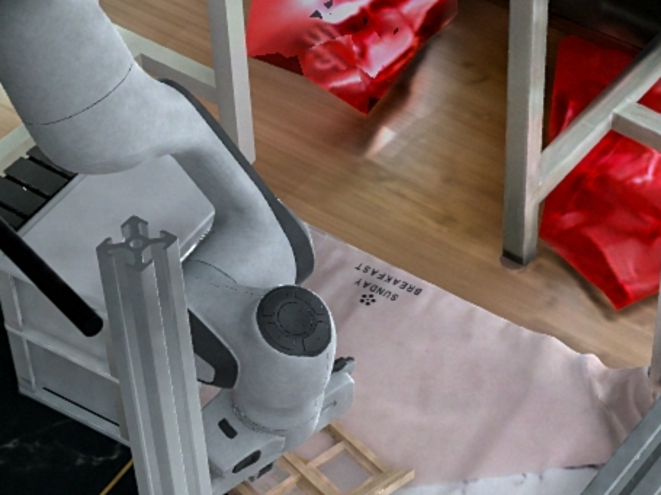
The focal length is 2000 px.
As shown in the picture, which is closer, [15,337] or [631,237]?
[15,337]

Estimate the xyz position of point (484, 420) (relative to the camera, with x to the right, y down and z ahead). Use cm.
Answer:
(16.0, 18.0, 207.6)

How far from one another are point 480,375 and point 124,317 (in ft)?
3.71

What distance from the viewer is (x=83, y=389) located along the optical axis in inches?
81.57

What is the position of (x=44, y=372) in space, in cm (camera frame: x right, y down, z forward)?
(-30.0, 13.1, 209.6)

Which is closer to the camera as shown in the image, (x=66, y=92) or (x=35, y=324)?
(x=66, y=92)

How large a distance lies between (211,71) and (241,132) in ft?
0.38

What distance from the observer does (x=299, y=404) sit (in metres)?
1.81

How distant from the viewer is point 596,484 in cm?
92.9

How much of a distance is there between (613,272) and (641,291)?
0.182 ft

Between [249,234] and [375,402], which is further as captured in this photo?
[375,402]

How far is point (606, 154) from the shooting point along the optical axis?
3423 millimetres

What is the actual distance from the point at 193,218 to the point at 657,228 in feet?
4.67

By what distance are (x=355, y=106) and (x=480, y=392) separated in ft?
5.04

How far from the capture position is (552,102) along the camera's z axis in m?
3.57

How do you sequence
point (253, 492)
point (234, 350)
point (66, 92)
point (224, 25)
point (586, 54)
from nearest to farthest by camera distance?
point (66, 92)
point (234, 350)
point (253, 492)
point (224, 25)
point (586, 54)

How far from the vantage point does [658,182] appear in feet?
10.94

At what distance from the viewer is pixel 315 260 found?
2.25 metres

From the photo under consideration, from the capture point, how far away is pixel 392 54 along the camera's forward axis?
3675 millimetres

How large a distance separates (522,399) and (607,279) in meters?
1.18

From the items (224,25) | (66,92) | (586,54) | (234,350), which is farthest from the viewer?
(586,54)

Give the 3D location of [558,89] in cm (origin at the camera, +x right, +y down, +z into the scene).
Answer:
(40.9, -28.4, 358.3)

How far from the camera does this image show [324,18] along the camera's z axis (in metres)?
3.65
